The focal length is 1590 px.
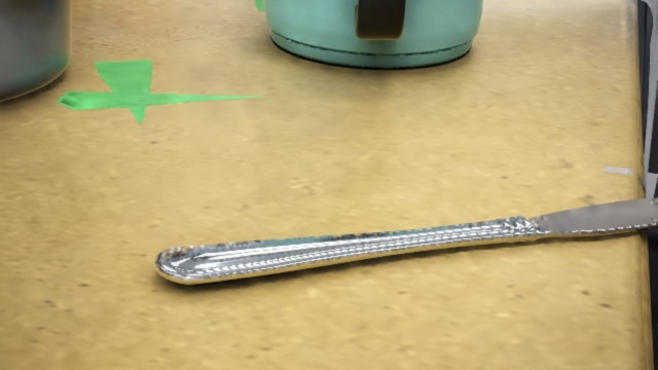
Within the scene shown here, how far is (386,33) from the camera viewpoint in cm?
58.9

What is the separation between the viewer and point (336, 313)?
42.0 cm

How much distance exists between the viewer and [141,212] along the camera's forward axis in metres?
0.481

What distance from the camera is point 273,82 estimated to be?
0.609 metres

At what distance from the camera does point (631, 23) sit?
28.15 inches

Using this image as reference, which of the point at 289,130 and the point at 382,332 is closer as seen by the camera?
the point at 382,332

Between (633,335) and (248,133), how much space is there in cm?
18.3

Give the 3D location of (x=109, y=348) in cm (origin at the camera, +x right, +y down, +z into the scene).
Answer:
(-5.5, 4.1, 39.6)

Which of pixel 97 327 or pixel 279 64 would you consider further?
pixel 279 64

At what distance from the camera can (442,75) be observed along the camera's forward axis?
0.627 m

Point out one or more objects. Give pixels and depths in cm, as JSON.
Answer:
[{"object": "butter knife", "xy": [337, 251], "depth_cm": 44.5}]

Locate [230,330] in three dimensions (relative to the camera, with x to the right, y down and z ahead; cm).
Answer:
(-2.5, 3.7, 40.9)

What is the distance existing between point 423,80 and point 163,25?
0.411 ft

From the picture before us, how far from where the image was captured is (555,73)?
25.05 inches

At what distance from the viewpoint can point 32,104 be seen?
57.2 cm

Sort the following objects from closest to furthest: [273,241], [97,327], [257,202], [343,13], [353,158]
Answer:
1. [97,327]
2. [273,241]
3. [257,202]
4. [353,158]
5. [343,13]

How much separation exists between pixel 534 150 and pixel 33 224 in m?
0.178

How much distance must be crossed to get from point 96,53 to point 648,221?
25.0 cm
